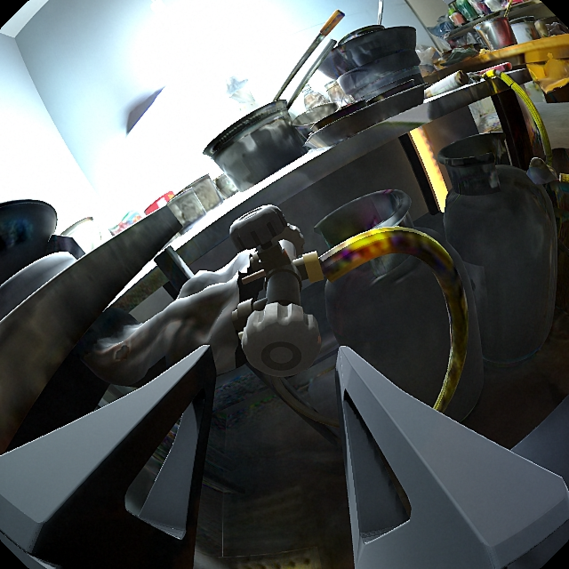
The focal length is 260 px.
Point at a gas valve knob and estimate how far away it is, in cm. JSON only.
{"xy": [283, 332], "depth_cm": 8.4}
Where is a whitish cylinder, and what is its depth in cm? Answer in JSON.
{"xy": [456, 80], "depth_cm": 31.5}
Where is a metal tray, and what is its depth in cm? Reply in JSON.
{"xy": [357, 121], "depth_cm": 35.8}
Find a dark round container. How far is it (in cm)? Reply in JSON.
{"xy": [395, 37], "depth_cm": 41.7}
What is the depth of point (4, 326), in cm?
8.3
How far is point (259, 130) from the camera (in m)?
0.533
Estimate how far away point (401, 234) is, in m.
0.129
